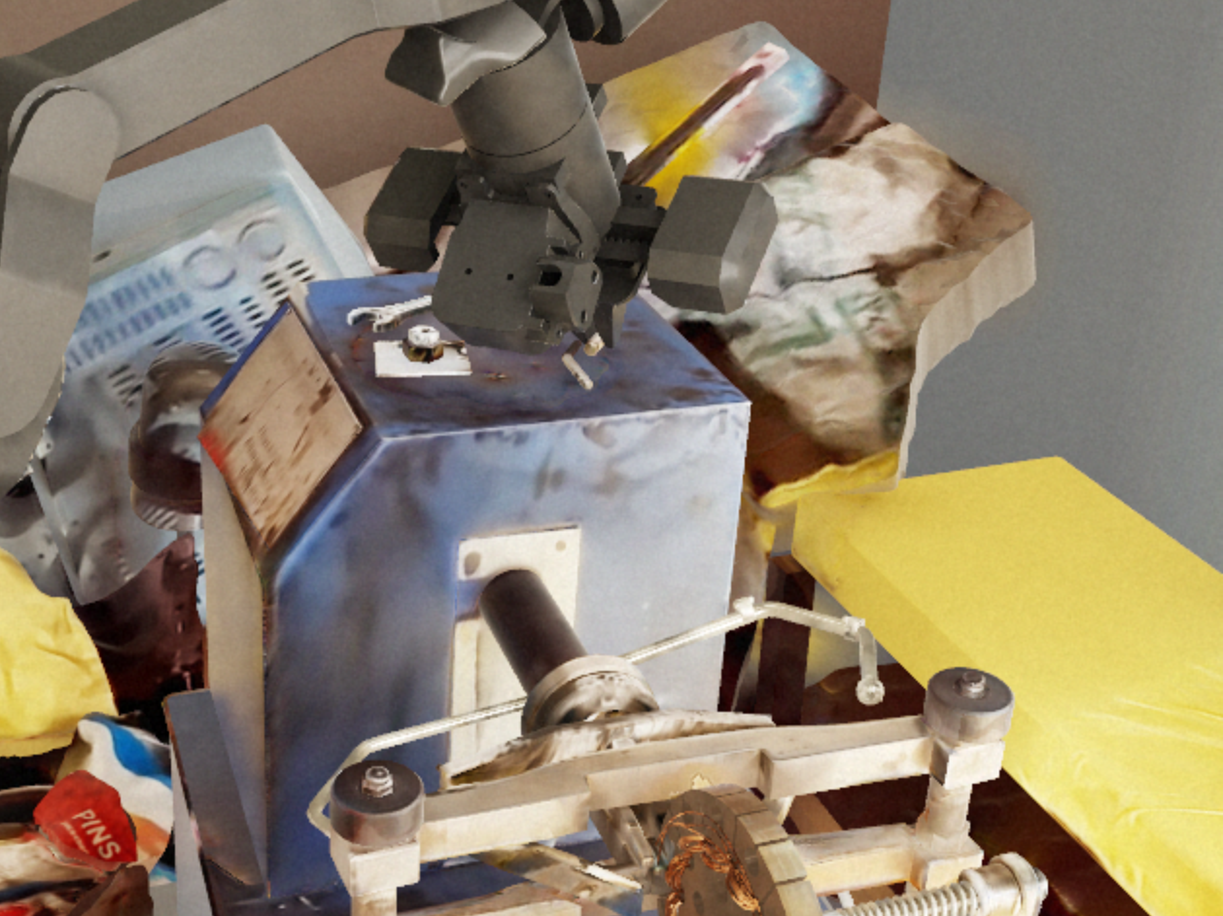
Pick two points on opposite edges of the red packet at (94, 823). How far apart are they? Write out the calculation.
Actual span ~ 5.3 cm
Edges: (64, 854), (120, 798)
Span in pixels = sqrt((120 - 64)**2 + (854 - 798)**2) = 79 px
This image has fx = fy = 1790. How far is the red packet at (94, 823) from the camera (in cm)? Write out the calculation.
Distance from the camera = focal length * actual span / span in pixels = 1790 * 5.3 / 79 = 120.1 cm
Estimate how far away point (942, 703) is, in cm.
72.2
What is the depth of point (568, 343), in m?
0.94
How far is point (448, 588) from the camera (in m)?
0.87
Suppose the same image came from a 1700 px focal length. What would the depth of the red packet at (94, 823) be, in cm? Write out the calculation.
Distance from the camera = focal length * actual span / span in pixels = 1700 * 5.3 / 79 = 114.1 cm
